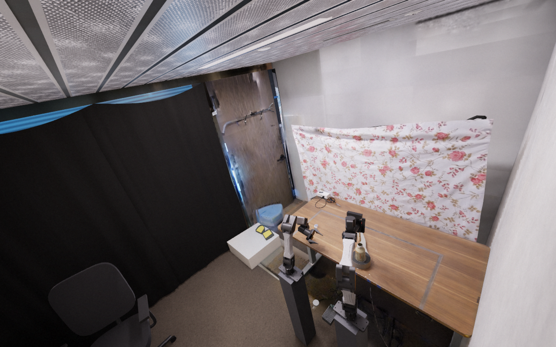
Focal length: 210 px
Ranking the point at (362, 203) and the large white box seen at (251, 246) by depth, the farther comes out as the large white box seen at (251, 246).
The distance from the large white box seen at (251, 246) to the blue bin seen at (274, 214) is 0.54 m.
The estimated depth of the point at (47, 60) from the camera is 0.63 m.
